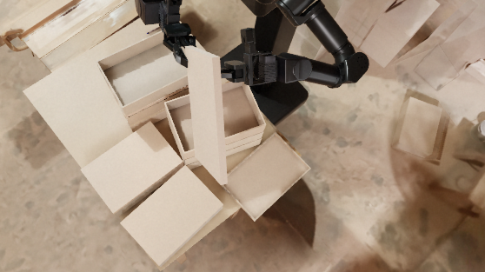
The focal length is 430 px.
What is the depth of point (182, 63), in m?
1.266
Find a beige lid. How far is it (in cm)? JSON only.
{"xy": [209, 65], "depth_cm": 108.8}
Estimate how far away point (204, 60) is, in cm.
111.2
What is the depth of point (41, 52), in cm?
202.1
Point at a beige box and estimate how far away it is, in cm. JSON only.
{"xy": [232, 145], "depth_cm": 181.6}
